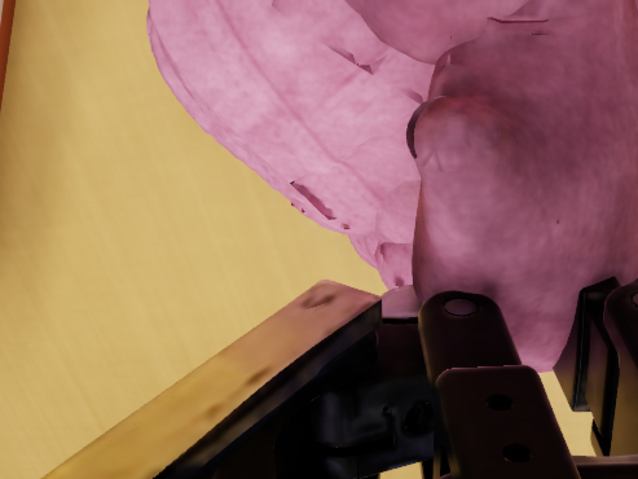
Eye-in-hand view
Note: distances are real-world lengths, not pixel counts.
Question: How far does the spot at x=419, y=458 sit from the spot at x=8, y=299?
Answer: Approx. 30.8 cm

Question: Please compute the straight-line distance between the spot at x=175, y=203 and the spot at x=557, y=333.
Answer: Approx. 22.6 cm

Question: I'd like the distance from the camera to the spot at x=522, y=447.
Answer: Approx. 9.2 cm

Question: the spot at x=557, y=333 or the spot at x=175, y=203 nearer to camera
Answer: The spot at x=557, y=333

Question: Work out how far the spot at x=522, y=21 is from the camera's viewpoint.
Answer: Approx. 13.1 cm

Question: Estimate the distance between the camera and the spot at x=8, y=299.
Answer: Approx. 39.8 cm

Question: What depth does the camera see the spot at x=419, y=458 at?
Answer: Approx. 13.0 cm

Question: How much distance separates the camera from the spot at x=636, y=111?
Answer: Approx. 13.9 cm

